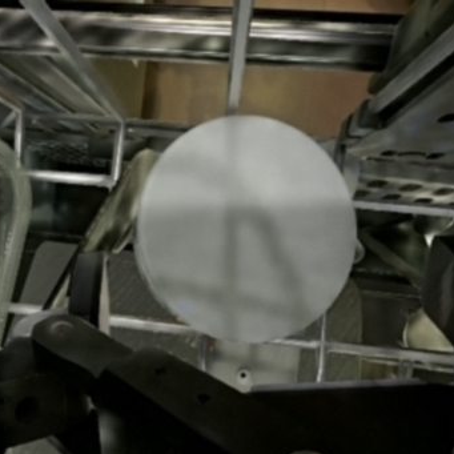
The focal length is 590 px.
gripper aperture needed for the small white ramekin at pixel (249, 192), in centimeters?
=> 7.2 centimeters.
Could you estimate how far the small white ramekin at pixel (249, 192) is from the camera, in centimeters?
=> 18.9 centimeters.
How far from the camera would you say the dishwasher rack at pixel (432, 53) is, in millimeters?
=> 120 millimeters.
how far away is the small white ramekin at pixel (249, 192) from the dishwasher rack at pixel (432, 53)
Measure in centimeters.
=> 7.5 centimeters.
